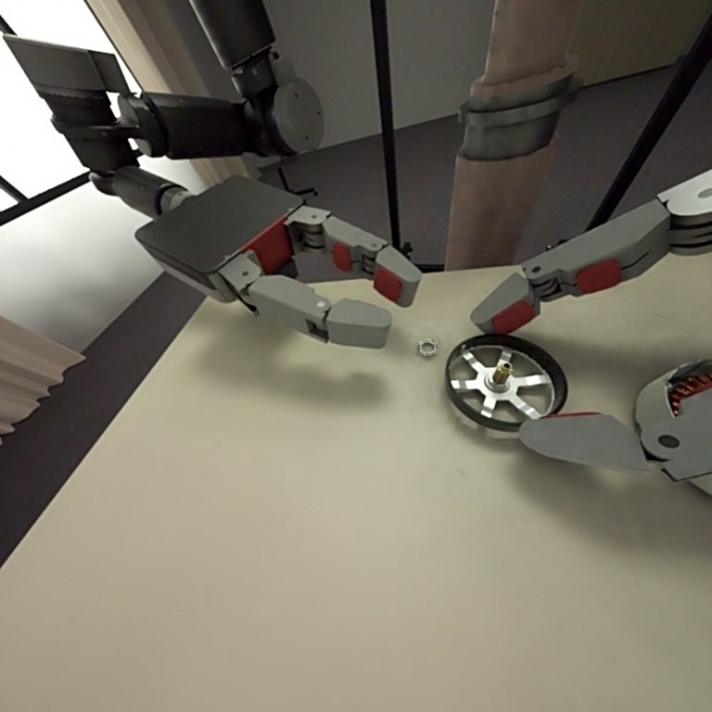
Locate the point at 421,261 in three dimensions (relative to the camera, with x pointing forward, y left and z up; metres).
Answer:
(1.620, -0.468, 0.673)

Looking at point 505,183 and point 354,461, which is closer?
point 354,461

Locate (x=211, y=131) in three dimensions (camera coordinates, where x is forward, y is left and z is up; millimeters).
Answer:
(326, 208, 324)

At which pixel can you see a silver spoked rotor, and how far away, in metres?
(494,384), 0.188 metres

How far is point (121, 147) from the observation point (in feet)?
0.901

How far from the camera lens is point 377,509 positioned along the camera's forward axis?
0.564ft

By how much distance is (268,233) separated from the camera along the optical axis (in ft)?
0.737

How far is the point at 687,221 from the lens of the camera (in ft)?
0.424

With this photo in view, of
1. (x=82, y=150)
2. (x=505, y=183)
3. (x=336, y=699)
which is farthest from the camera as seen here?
(x=505, y=183)

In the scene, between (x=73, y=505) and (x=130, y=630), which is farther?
(x=73, y=505)

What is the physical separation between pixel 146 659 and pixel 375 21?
1392mm

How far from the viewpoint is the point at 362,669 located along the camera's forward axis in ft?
0.426

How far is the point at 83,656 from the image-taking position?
16.0cm

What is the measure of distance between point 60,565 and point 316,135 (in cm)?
58.6

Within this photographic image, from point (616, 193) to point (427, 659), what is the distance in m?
1.388

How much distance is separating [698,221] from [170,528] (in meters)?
0.424

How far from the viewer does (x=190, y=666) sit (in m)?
0.146

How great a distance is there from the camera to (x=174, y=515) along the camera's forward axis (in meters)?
0.201
